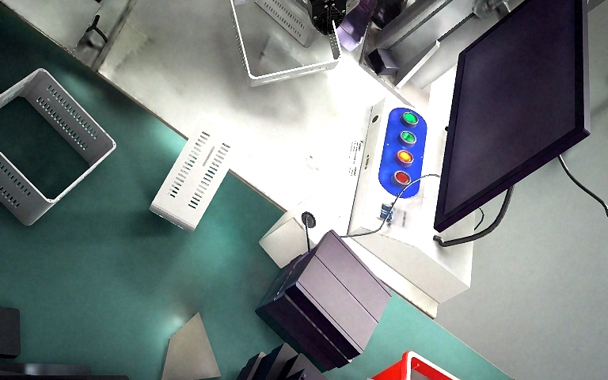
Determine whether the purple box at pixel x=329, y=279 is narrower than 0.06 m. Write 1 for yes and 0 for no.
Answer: 0
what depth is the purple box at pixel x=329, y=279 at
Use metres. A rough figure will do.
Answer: 1.2 m
